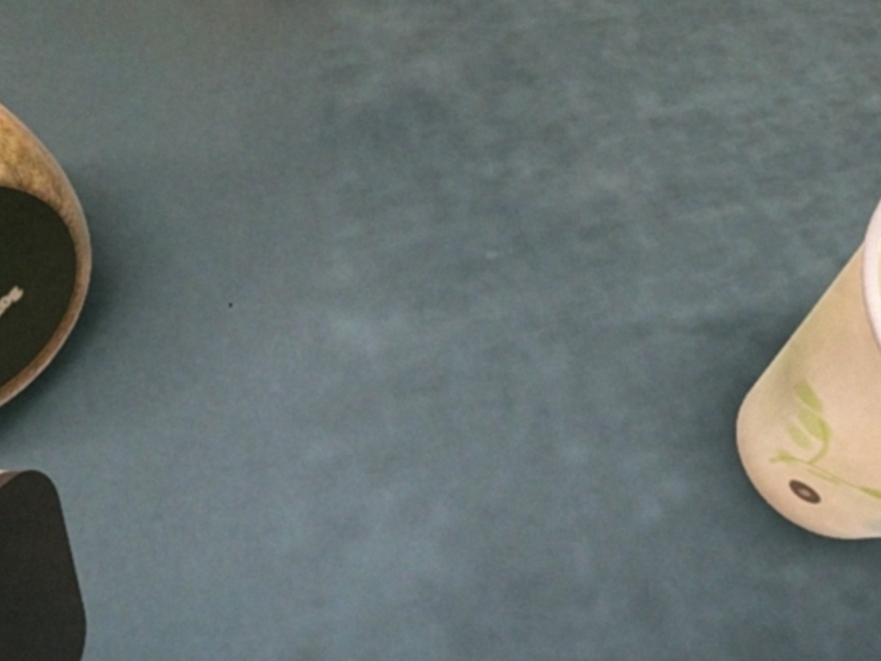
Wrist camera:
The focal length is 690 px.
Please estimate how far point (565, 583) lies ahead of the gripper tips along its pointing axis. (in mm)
It's 90 mm.

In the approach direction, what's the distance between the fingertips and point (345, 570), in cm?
About 9.1 cm along the axis.

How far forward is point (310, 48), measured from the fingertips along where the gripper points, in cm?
21.5 cm forward.

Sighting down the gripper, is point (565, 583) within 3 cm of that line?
no

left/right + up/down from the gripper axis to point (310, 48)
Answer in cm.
You'd move 6.2 cm left and 6.4 cm up.

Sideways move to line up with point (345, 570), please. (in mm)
Best guess: 37 mm left.

